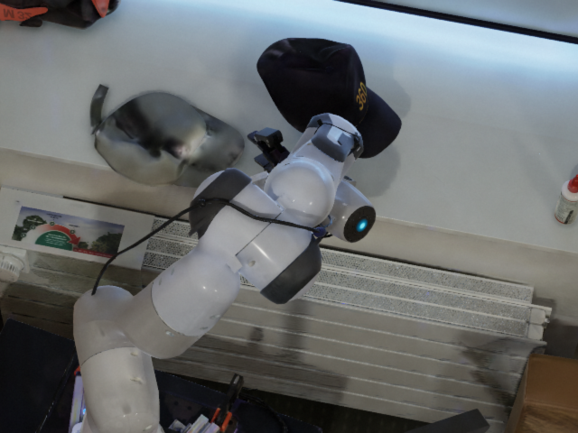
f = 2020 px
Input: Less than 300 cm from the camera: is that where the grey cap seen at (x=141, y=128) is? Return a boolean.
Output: false
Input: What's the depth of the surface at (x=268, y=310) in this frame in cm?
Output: about 384 cm
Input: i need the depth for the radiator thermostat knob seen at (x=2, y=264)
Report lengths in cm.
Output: about 381 cm
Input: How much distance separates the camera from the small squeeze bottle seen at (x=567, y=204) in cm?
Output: about 360 cm
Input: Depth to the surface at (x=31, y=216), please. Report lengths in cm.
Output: about 384 cm
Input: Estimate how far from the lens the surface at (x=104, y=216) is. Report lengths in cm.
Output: about 385 cm
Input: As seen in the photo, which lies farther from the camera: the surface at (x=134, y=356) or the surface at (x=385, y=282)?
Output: the surface at (x=385, y=282)
